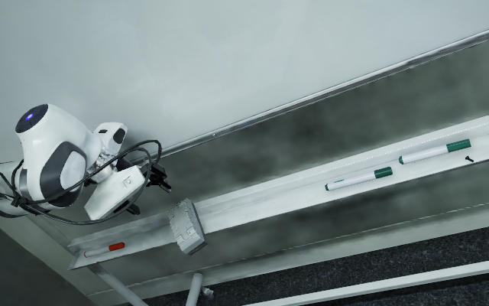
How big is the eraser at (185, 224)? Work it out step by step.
Physical span ≈ 13.2 cm
Opposite edges: (177, 203), (195, 252)
Span in the image = √((195 − 177)² + (252 − 203)²) = 52 px
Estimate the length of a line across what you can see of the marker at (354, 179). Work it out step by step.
Physical span ≈ 10.7 cm
Opposite edges: (325, 187), (374, 175)
Span in the image = √((374 − 325)² + (187 − 175)²) = 50 px
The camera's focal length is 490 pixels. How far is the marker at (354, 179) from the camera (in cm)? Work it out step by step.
Depth = focal length × physical span ÷ span in the image = 490 × 10.7 ÷ 50 = 104.9 cm
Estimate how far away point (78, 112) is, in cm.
103.8
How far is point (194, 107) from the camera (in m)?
0.983
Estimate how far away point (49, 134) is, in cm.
81.4
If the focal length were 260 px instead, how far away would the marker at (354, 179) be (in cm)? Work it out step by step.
Depth = focal length × physical span ÷ span in the image = 260 × 10.7 ÷ 50 = 55.6 cm
